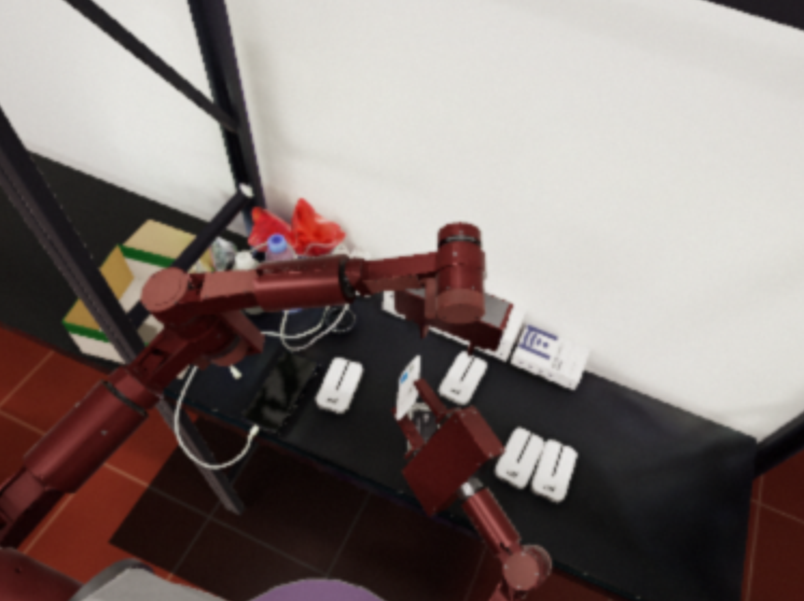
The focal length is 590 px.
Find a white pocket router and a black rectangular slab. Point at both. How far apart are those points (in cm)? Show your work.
White pocket router: at (462, 375), depth ≈ 116.3 cm
Black rectangular slab: at (266, 412), depth ≈ 108.4 cm
Gap across the image ≈ 36.9 cm
Depth gap = 116.3 - 108.4 = 7.9 cm
Distance = √(gap across the image² + depth gap²) = √(36.9² + 7.9²) = 37.7 cm
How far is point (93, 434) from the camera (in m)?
0.70
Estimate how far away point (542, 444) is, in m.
1.10
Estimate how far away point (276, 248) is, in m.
1.07
